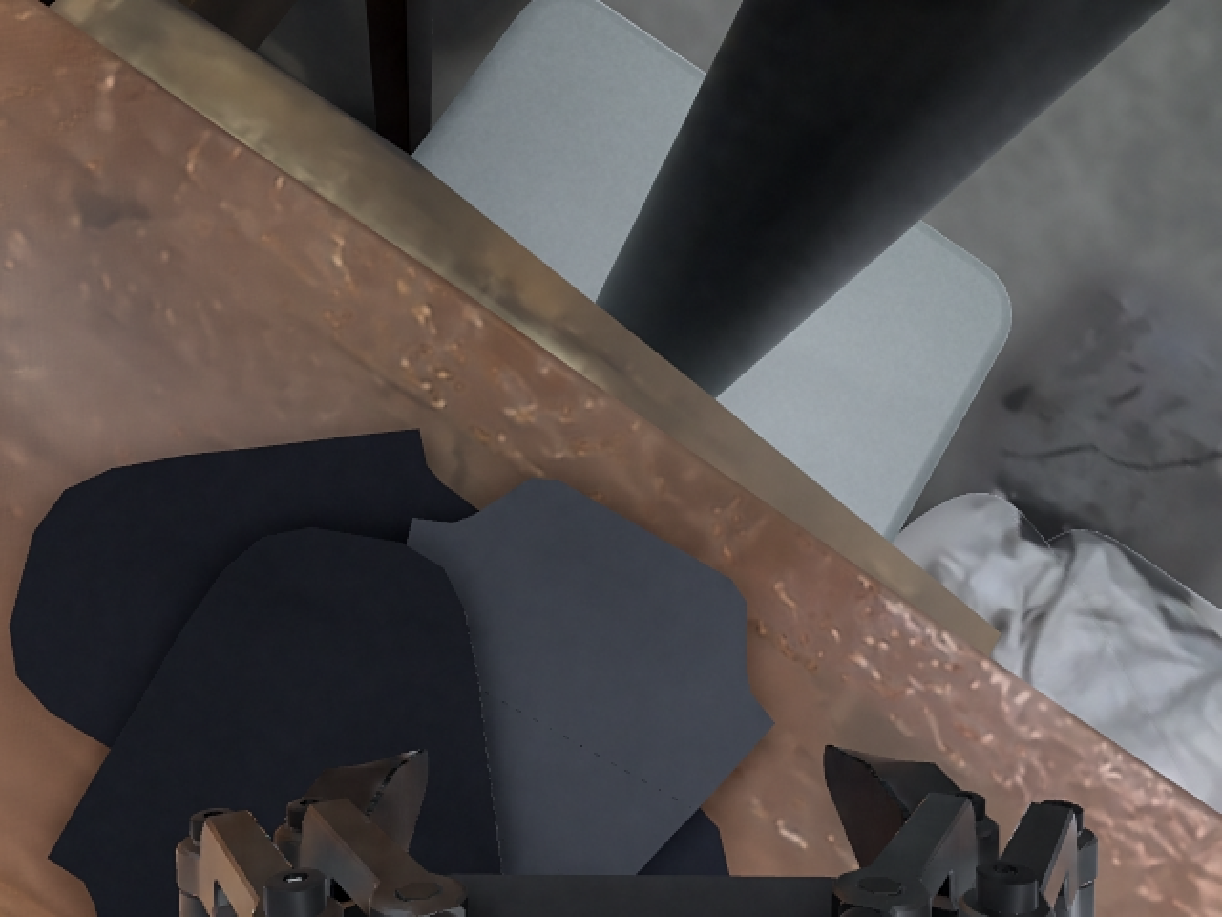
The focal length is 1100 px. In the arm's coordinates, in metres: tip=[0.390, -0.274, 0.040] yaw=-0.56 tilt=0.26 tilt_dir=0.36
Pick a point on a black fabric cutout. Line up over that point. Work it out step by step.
Black fabric cutout: at (73, 591)
Going straight down, the gripper lands at: (585, 735)
Error right in the image ~ -0.131 m
Error up in the image ~ 0.038 m
Image right, in the arm's axes = (cos(yaw), sin(yaw)) = (cos(-0.56), sin(-0.56)) = (0.847, -0.531)
Image up, in the arm's axes = (-sin(yaw), cos(yaw)) = (0.531, 0.847)
Move = error right * image right + error up * image up = -0.131 * (0.847, -0.531) + 0.038 * (0.531, 0.847) = (-0.091, 0.102) m
Target = tip + move = (0.390, -0.274) + (-0.091, 0.102) = (0.299, -0.172) m
Distance to move = sqrt((-0.091)**2 + 0.102**2) = 0.137 m
Lined up already (within 0.02 m)? 0.137 >= 0.02, so no
